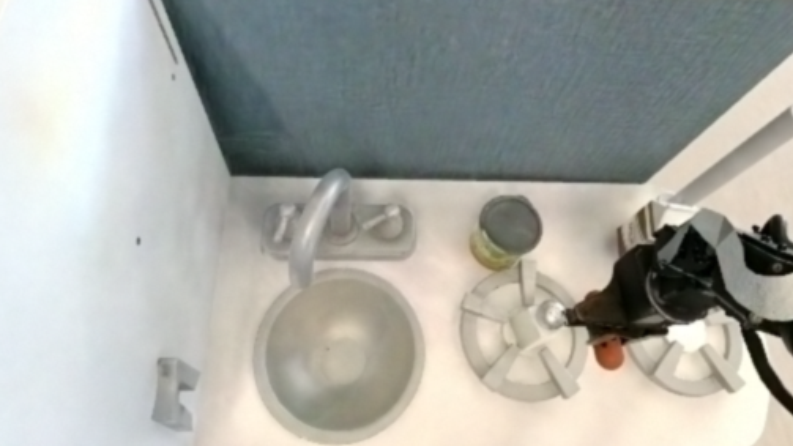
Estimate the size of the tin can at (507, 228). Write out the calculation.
Real size ≈ 8.2 cm
Edges: (476, 260), (531, 205)
Apparent size = sqrt((531 - 476)^2 + (260 - 205)^2) = 78 px
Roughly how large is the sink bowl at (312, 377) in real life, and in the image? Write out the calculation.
Real size ≈ 16.1 cm
Edges: (338, 268), (338, 444)
Apparent size = 444 - 268 = 176 px
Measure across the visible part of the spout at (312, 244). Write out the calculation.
Real size ≈ 10.0 cm
Edges: (292, 286), (348, 175)
Apparent size = sqrt((348 - 292)^2 + (286 - 175)^2) = 124 px
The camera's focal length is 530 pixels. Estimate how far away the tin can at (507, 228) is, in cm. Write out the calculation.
Depth = focal length * real size / apparent size = 530 * 8.2 / 78 = 55.7 cm
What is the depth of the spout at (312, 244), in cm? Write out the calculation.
Depth = focal length * real size / apparent size = 530 * 10.0 / 124 = 42.7 cm
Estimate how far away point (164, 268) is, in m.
0.38
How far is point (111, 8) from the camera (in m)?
0.28
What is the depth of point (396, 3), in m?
0.37
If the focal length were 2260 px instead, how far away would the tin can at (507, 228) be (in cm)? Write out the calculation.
Depth = focal length * real size / apparent size = 2260 * 8.2 / 78 = 237.6 cm
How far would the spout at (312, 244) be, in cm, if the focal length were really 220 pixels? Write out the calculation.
Depth = focal length * real size / apparent size = 220 * 10.0 / 124 = 17.7 cm
